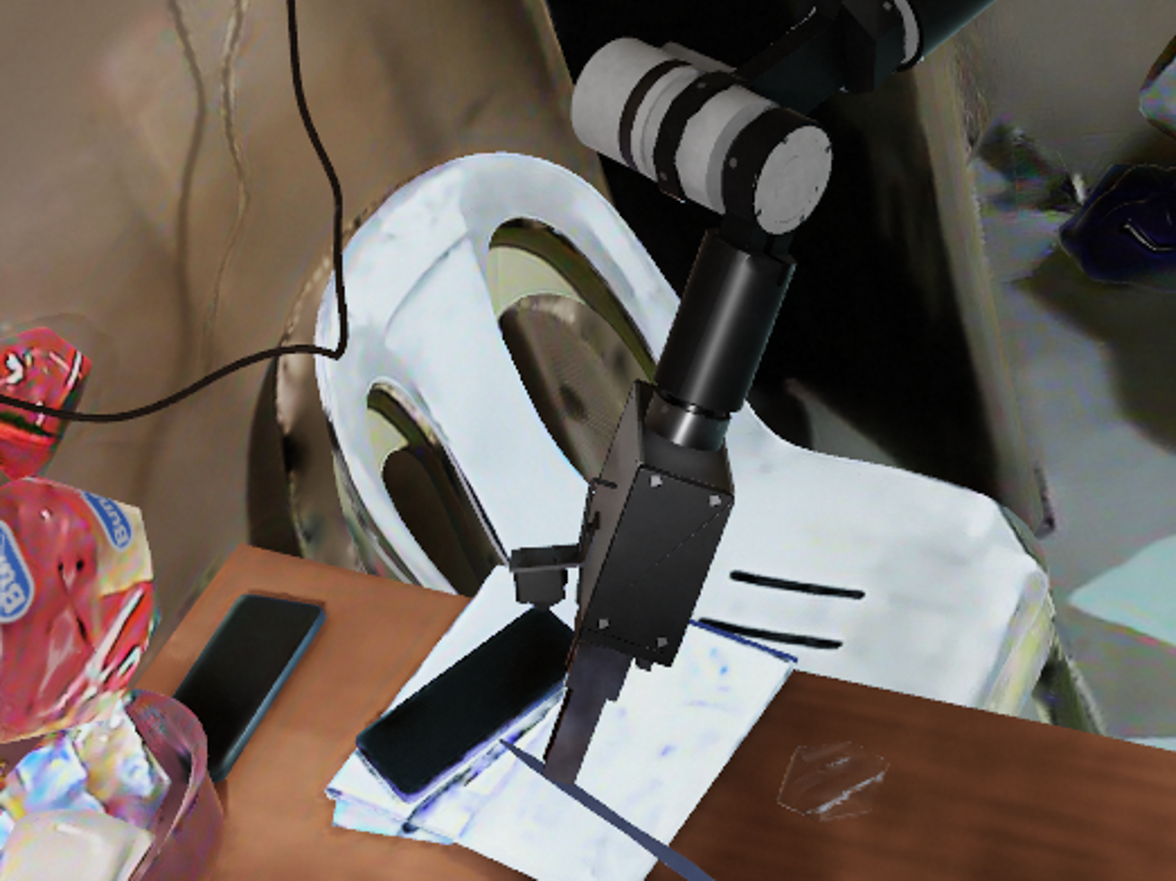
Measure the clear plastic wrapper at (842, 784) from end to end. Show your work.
True size ≈ 5.8 cm
Opposite edges: (789, 763), (873, 797)
Size in the image = √((873 - 789)² + (797 - 763)²) = 91 px
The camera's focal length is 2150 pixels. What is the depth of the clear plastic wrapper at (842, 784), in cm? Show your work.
Distance = focal length · true size / size in the image = 2150 · 5.8 / 91 = 137.0 cm
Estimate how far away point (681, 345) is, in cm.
95.8
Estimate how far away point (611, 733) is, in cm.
140.0
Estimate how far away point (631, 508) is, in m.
0.92
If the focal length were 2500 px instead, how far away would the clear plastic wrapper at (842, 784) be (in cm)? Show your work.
Distance = focal length · true size / size in the image = 2500 · 5.8 / 91 = 159.3 cm
